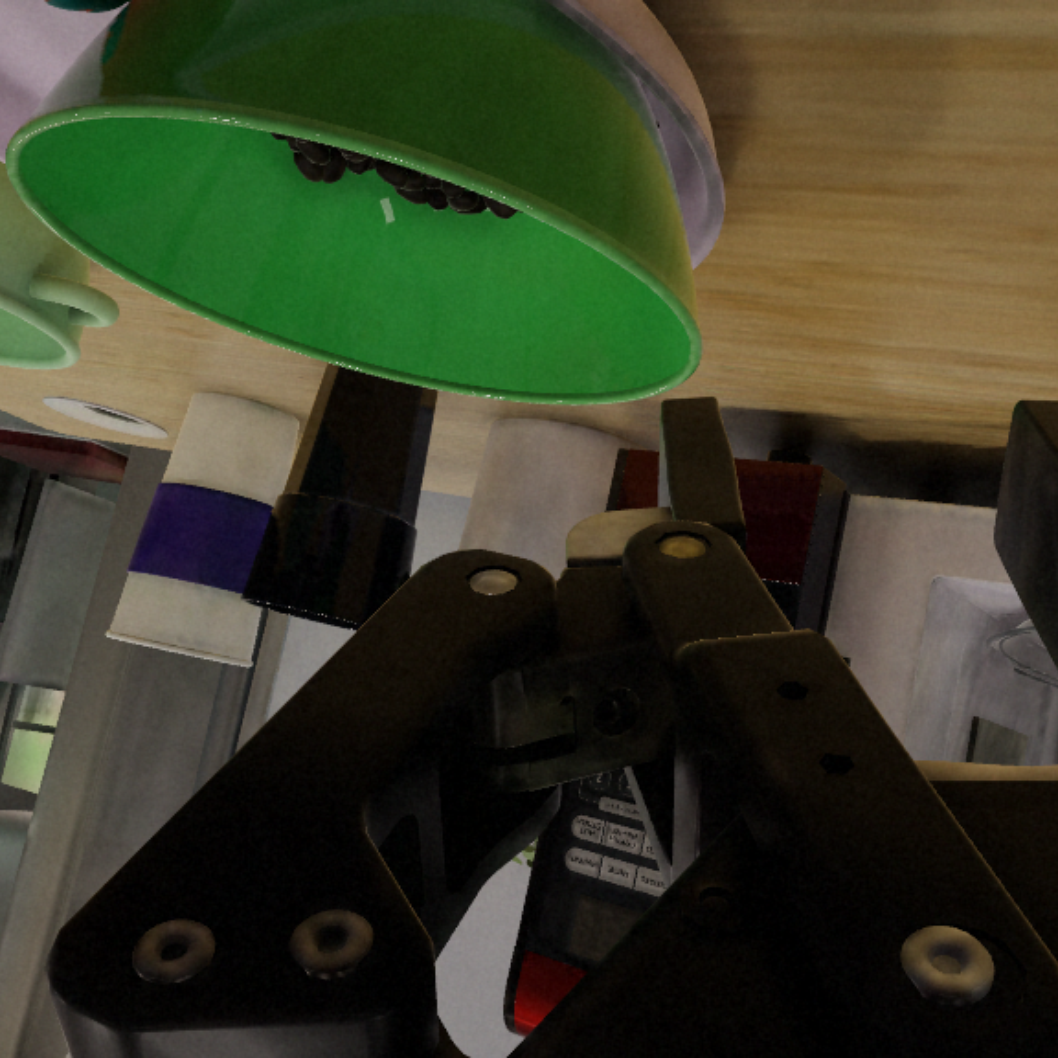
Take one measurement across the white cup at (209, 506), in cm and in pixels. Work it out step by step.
Physical size ≈ 16.0 cm
Edge pixels: (178, 653), (234, 395)
Apparent size = √((234 - 178)² + (653 - 395)²) = 264 px
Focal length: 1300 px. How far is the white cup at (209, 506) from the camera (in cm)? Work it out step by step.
Distance = focal length · physical size / apparent size = 1300 · 16.0 / 264 = 78.8 cm
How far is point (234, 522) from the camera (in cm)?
78.3
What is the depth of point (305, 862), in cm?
8.9
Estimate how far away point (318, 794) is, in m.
0.095
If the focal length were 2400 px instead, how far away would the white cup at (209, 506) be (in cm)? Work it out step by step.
Distance = focal length · physical size / apparent size = 2400 · 16.0 / 264 = 145.5 cm
